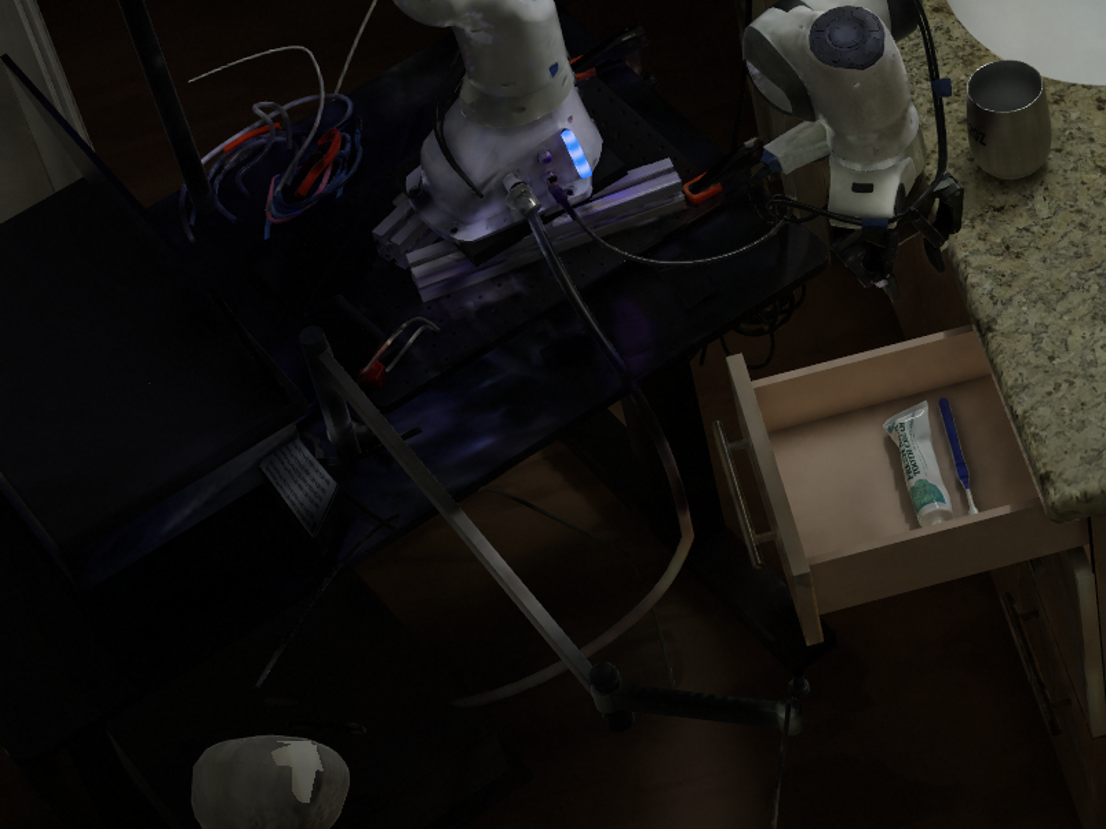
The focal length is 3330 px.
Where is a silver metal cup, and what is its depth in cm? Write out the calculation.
Position in the image: (1000, 92)
Endpoints: (1009, 59), (1009, 178)
Apparent size = 178 - 59 = 119 px
Real size ≈ 12.3 cm
Depth = focal length * real size / apparent size = 3330 * 12.3 / 119 = 344.2 cm
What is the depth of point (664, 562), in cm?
426.1
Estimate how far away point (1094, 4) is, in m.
3.85
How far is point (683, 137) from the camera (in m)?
3.75
